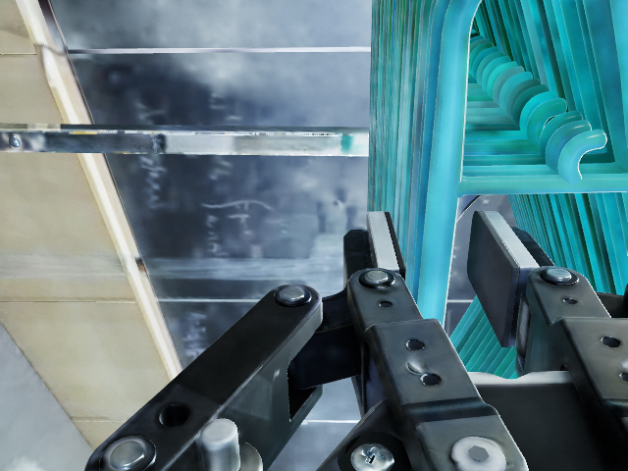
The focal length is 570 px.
- Determine whether the surface at (567, 74) is within 50 millimetres of the end-effector fingertips. (Y/N)
- N
- How far away is the surface at (392, 50) from the hand's fingertips?
- Approximately 120 millimetres.
- After going 300 millimetres forward, am I still short of the surface at (481, 38)? (Y/N)
- N
- For alignment with the surface at (481, 38), how much vertical motion in the tool frame does the gripper need?
- 42 millimetres up relative to the gripper axis.
- Give me the side offset to the surface at (481, 38), measured from the fingertips.
- Just about 45 millimetres to the right.
